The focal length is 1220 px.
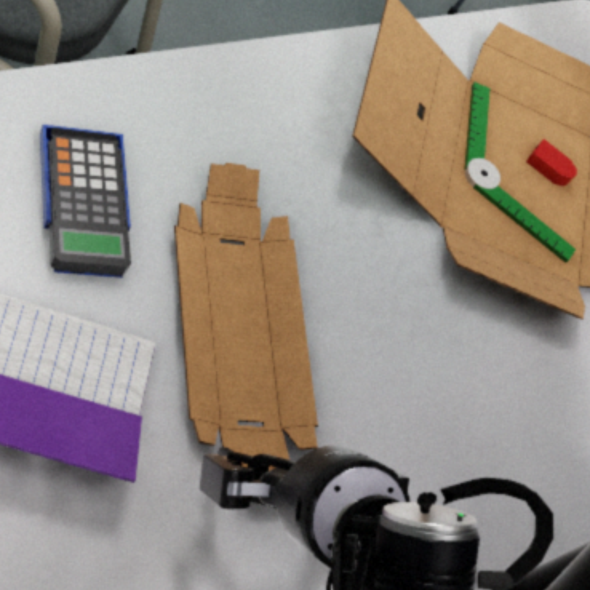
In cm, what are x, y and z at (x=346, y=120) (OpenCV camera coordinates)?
(5.1, -17.2, 121.1)

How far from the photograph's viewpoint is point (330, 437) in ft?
3.350

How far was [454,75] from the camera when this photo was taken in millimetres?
1285

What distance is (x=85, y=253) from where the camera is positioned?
999mm

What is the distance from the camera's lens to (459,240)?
3.845ft

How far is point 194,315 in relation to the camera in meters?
1.019

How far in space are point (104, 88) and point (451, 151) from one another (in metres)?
0.356

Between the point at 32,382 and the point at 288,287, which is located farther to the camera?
the point at 288,287

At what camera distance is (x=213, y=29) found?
2.262m

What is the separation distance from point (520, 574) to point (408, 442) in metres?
0.389

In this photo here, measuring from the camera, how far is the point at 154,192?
107.9 centimetres

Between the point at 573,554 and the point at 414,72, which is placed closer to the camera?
the point at 573,554

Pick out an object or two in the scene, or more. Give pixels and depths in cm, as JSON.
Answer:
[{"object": "calculator", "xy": [80, 202], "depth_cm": 102.2}, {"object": "notebook", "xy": [31, 406], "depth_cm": 90.2}]

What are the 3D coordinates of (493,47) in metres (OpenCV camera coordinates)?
(0.212, -0.265, 1.314)

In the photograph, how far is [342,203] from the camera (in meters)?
1.156

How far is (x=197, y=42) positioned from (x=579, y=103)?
3.451ft

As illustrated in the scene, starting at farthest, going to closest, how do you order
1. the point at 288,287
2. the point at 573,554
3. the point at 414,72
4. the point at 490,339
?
the point at 414,72
the point at 490,339
the point at 288,287
the point at 573,554

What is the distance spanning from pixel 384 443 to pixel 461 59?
0.484 metres
